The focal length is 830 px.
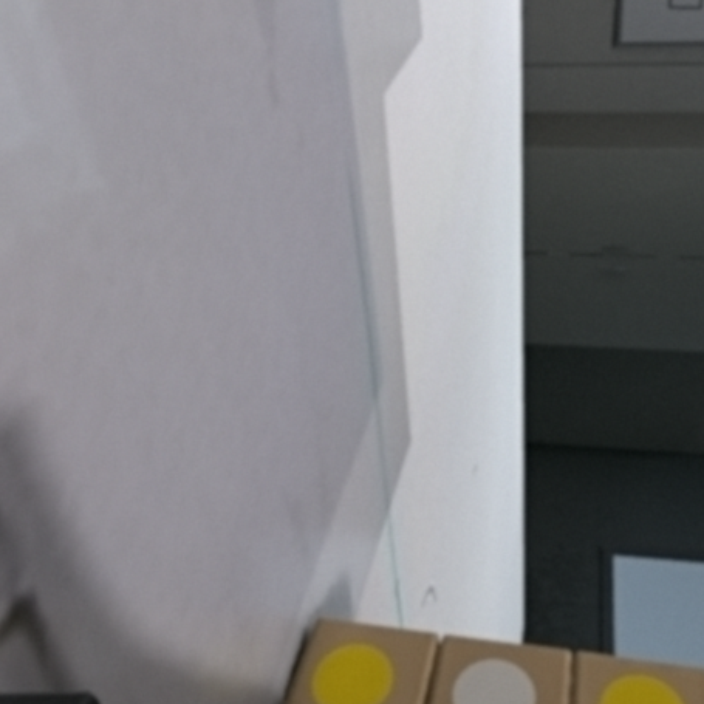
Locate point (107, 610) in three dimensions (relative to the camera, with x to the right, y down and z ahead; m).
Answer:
(-0.031, 0.033, 0.115)

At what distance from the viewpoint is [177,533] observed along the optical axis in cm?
13.2

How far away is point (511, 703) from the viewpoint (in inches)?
6.80

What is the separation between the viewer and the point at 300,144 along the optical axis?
0.572 ft

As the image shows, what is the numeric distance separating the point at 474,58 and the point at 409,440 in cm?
22.3

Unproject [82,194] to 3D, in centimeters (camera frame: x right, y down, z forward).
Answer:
(-3.2, -1.9, 10.3)

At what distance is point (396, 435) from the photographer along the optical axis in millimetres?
283

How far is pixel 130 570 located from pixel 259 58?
0.09 metres

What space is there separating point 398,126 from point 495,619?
53.9 centimetres

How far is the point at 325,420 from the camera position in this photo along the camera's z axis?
0.20 m

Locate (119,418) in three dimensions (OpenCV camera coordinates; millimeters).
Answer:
(-30, 8, 114)

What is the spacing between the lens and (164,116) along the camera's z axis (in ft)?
0.39

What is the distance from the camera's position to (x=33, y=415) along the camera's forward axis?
97 millimetres

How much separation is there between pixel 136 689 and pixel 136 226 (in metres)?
0.07

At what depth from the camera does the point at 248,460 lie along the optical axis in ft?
0.52

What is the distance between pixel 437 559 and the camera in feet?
1.25
